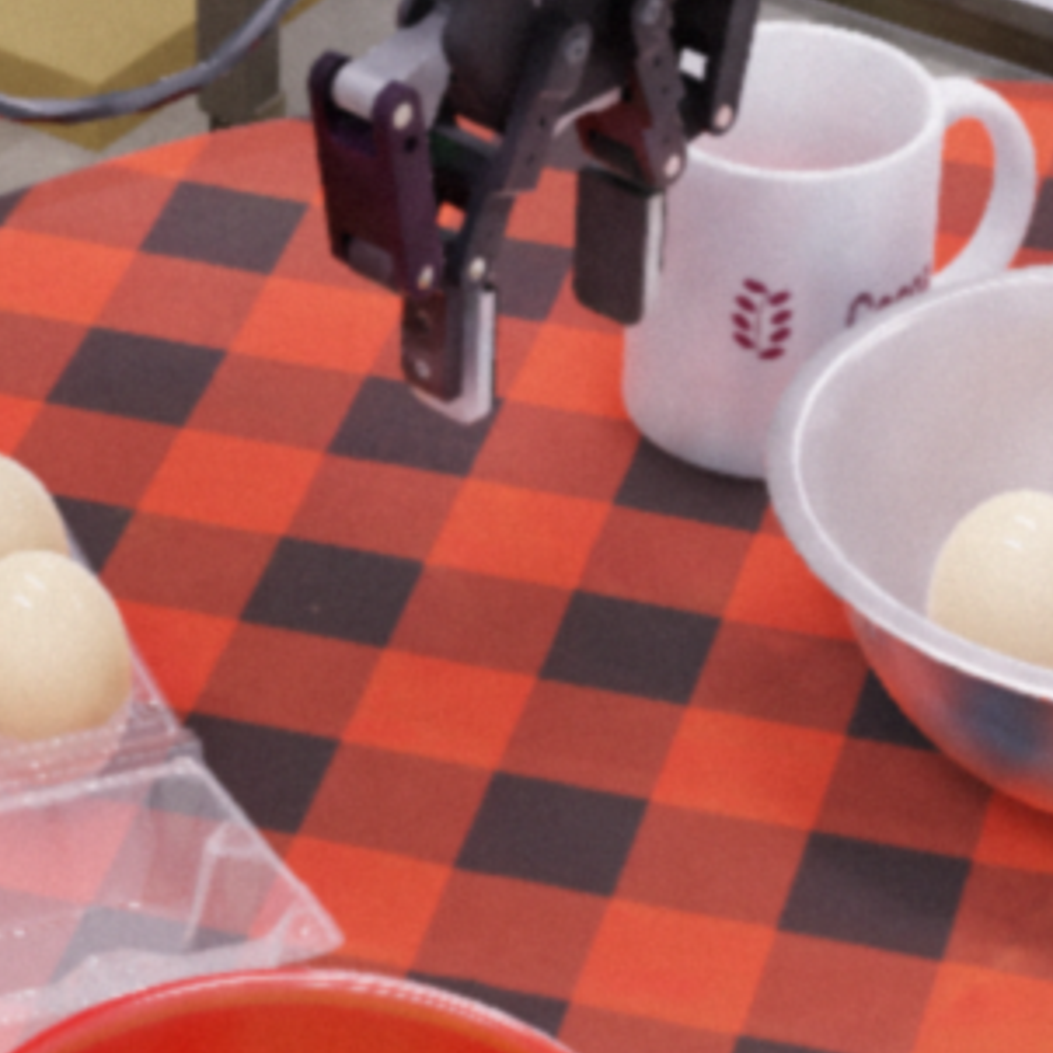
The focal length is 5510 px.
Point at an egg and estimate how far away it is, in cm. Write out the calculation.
Position in the image: (74, 646)
Edge pixels: (20, 554), (50, 735)
Apparent size = sqrt((50 - 20)^2 + (735 - 554)^2) = 183 px
Actual size ≈ 4.4 cm
Distance = focal length * actual size / apparent size = 5510 * 4.4 / 183 = 132.5 cm
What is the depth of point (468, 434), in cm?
150.1
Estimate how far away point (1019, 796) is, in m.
1.349
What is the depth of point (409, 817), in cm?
136.3
